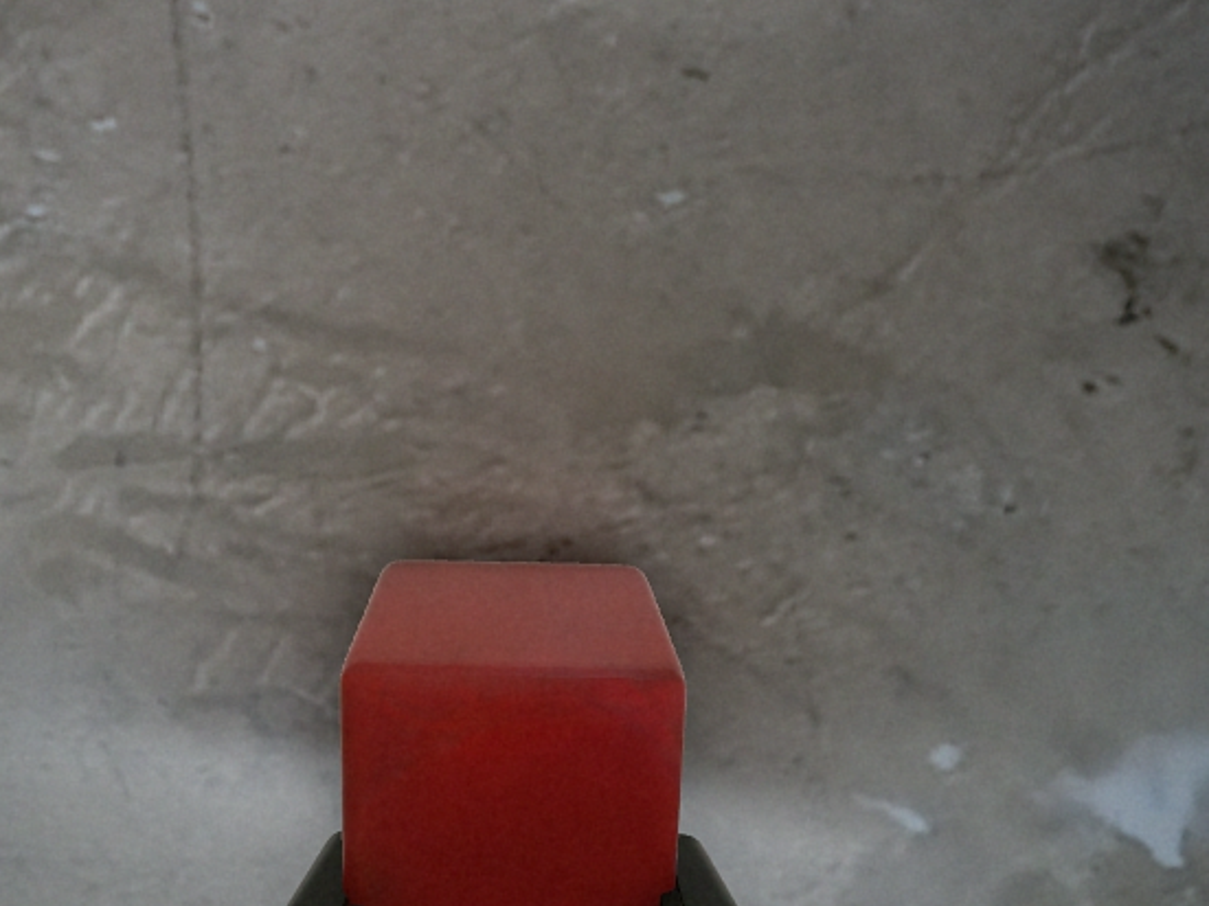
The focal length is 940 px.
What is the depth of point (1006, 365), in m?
0.102
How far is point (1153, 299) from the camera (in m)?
0.100
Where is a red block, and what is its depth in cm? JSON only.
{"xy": [468, 817], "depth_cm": 8.0}
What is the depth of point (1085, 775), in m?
0.113
